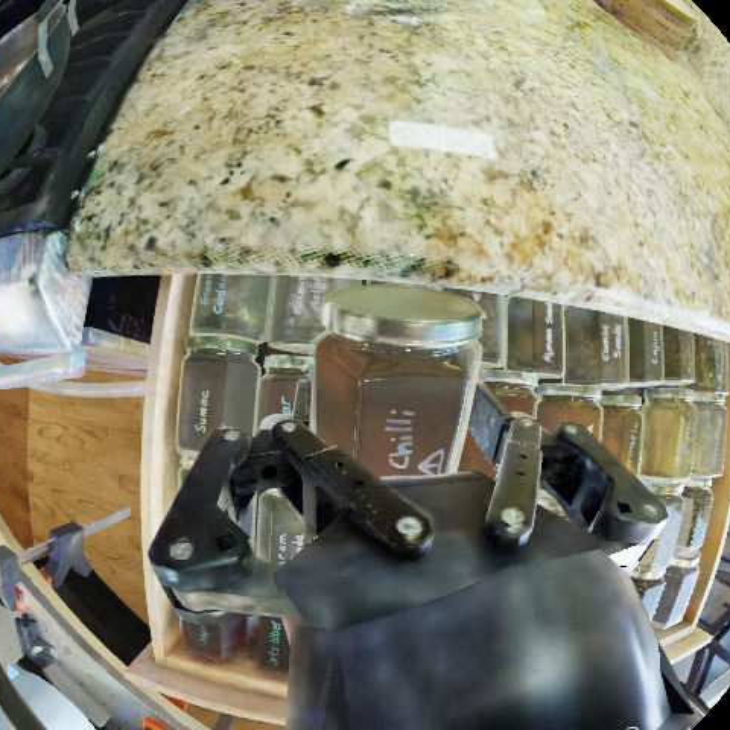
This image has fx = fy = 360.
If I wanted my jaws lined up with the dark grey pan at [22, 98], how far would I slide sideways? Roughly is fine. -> Left 24 centimetres.
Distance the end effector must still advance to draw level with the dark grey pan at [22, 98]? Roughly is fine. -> Approx. 4 centimetres.
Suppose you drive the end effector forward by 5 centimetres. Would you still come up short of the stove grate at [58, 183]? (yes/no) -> Yes.
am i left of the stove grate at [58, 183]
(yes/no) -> No.
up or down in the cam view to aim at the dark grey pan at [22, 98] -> Up.
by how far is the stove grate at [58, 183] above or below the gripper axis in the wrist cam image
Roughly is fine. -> Up 13 centimetres.
